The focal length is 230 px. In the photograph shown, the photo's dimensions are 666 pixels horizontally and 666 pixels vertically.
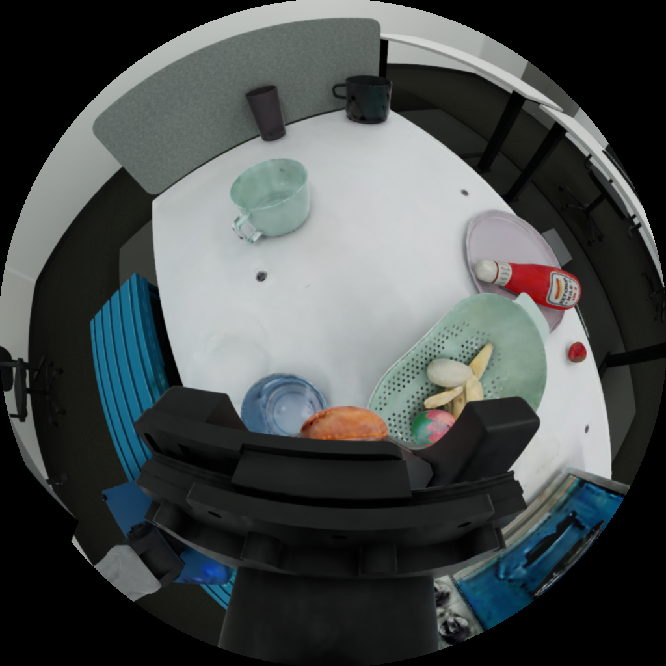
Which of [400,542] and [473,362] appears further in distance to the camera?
[473,362]

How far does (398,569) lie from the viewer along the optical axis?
24 millimetres

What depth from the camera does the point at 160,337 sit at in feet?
1.360

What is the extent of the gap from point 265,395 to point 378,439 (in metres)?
0.214

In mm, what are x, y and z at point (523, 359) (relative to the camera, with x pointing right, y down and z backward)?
(266, 38, -243)

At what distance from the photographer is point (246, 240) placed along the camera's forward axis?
31.9 centimetres

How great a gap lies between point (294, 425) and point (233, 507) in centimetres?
29.9

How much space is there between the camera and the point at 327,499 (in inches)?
1.13

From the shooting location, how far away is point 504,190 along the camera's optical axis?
1049mm

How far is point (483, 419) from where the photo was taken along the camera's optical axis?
0.041m

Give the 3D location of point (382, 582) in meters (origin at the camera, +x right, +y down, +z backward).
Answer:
(0.010, 0.050, -0.026)

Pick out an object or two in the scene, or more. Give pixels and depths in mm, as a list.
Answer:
- green mug (268, 201): 386 mm
- tall dark cup (271, 123): 385 mm
- green strainer (525, 377): 237 mm
- big black cup (363, 100): 365 mm

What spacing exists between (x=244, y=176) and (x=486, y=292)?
0.456m

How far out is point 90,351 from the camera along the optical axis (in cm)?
100.4

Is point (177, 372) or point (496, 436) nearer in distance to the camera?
point (496, 436)

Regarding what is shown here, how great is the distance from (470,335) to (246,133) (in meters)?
0.717

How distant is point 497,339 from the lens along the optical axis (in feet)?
0.914

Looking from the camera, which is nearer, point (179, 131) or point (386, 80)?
point (179, 131)
